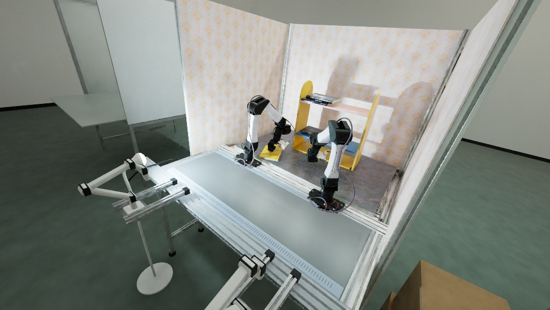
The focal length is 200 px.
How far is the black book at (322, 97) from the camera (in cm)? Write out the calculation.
Real size ≈ 22.3 cm
Endpoints: (308, 94), (338, 101)
Size in pixels = √((338 − 308)² + (101 − 94)²) = 31 px
Depth = focal length × real size ÷ size in pixels = 200 × 22.3 ÷ 31 = 143.9 cm
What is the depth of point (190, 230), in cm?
180.7
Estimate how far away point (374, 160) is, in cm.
164.7
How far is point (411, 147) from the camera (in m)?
1.461
